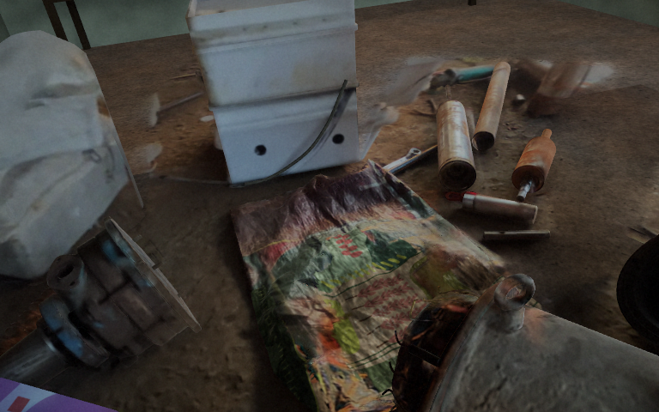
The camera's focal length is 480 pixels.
Operator: Report the depth value at the long metal tube near 486,139. Reply in plain English.
Robot: That's 1512 mm.
Operator: Report the depth value at the surface at 170,331. Reply in plain English.
Robot: That's 876 mm.
Operator: Report the depth value at the short pipe near 543,233. Reply in plain English.
Robot: That's 1074 mm.
Operator: Report the depth value at the copper brown rotor near 535,173. Reply in plain English.
Robot: That's 1193 mm.
Operator: Report the depth value at the thick metal cylinder near 462,161. Reply in plain English.
Robot: That's 1269 mm.
Operator: Report the depth value at the small steel cylinder near 470,202. Reply in plain English.
Robot: That's 1176 mm.
